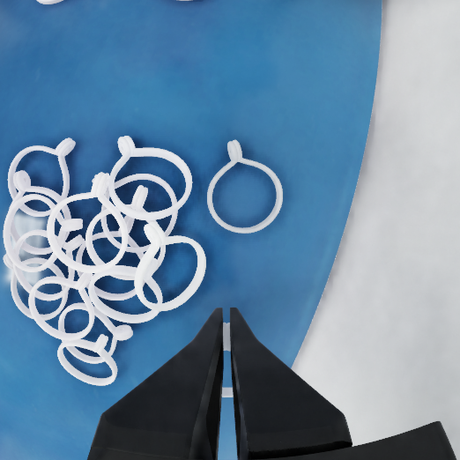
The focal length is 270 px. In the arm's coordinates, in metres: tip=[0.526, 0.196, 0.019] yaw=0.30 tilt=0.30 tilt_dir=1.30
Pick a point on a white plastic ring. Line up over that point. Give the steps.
White plastic ring: at (231, 148)
Going straight down, the gripper lands at: (213, 281)
Gap right in the image ~ 0.012 m
Gap up in the image ~ 0.079 m
Image right, in the arm's axes = (cos(yaw), sin(yaw)) = (cos(0.30), sin(0.30)) = (0.955, 0.296)
Image up, in the arm's axes = (-sin(yaw), cos(yaw)) = (-0.296, 0.955)
Move = gap right * image right + gap up * image up = 0.012 * (0.955, 0.296) + 0.079 * (-0.296, 0.955) = (-0.012, 0.079) m
Target = tip + move = (0.526, 0.196) + (-0.012, 0.079) = (0.514, 0.275) m
Length of the move = sqrt((-0.012)**2 + 0.079**2) = 0.080 m
Lined up before the move (within 0.02 m)? 0.080 >= 0.02, so no
